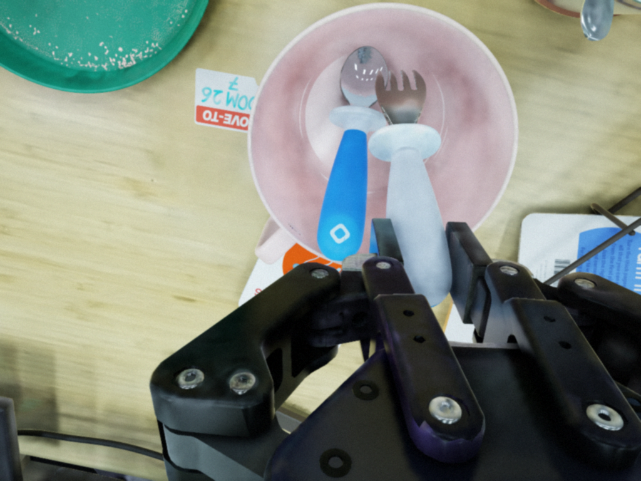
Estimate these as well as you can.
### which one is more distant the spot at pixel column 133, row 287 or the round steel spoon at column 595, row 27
The spot at pixel column 133, row 287 is further.

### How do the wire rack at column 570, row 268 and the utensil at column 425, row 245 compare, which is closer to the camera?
Looks like the utensil.

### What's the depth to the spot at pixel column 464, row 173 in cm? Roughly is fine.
Looks like 26 centimeters.

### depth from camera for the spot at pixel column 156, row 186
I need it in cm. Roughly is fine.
Depth: 32 centimeters.

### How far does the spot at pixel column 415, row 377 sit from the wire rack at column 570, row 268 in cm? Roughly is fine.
About 23 centimeters.

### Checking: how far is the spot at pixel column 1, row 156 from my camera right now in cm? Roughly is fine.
The camera is 31 centimeters from the spot at pixel column 1, row 156.

